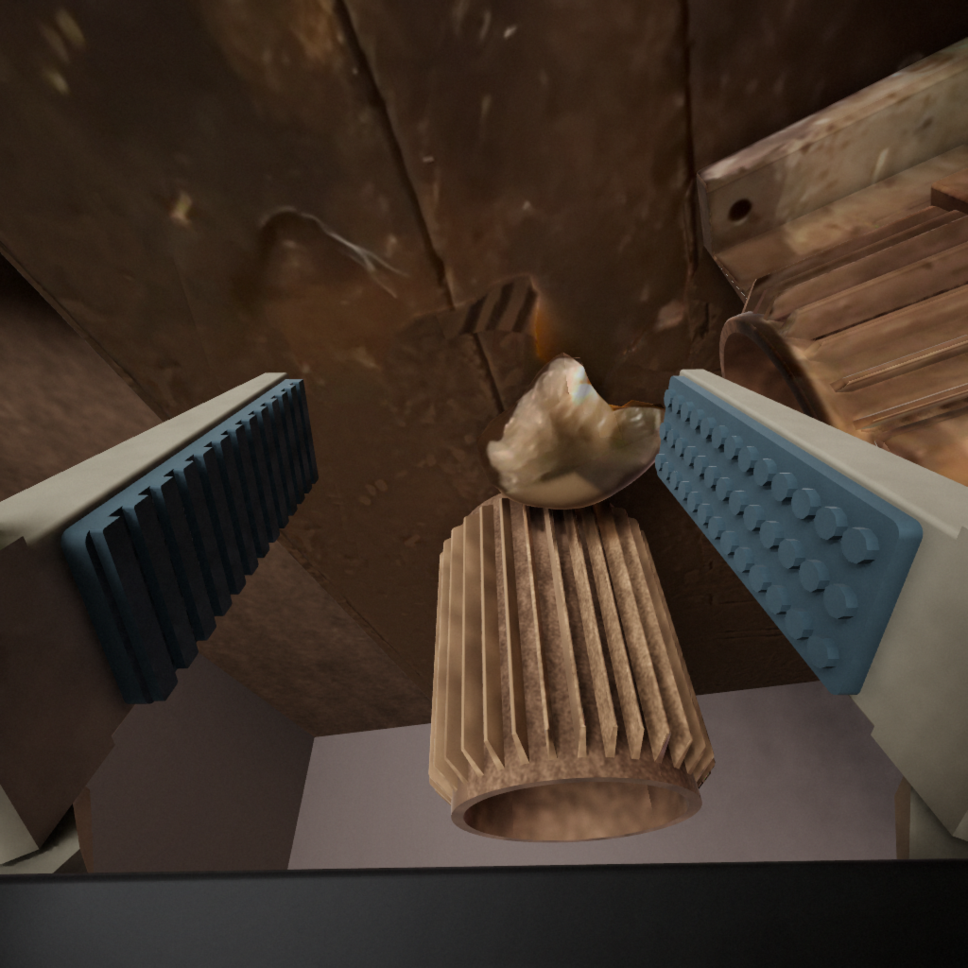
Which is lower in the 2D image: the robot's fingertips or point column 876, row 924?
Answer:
point column 876, row 924
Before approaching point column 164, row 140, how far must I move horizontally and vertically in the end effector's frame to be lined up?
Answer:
left: 14.2 centimetres / up: 7.4 centimetres
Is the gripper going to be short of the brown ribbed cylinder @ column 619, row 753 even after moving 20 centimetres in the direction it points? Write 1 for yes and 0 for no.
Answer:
0
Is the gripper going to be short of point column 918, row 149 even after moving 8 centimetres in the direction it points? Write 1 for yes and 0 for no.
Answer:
1
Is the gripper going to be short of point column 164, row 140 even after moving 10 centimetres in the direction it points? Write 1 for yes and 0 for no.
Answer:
1
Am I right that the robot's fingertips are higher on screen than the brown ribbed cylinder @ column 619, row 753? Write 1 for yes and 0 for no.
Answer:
1
